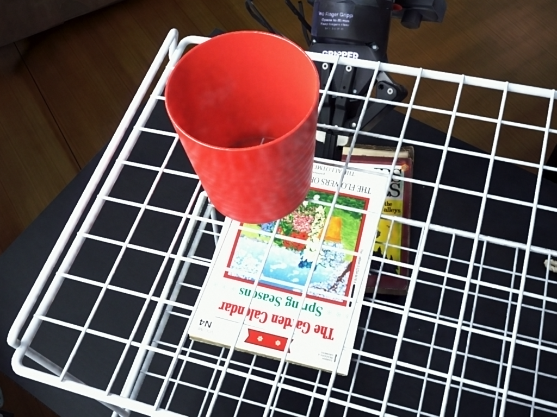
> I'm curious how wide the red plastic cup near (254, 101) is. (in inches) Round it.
3
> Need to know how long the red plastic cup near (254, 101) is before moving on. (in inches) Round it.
4
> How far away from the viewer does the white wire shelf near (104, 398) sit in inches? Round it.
13
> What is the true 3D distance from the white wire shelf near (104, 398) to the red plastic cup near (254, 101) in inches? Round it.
7
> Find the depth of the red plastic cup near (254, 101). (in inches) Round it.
15
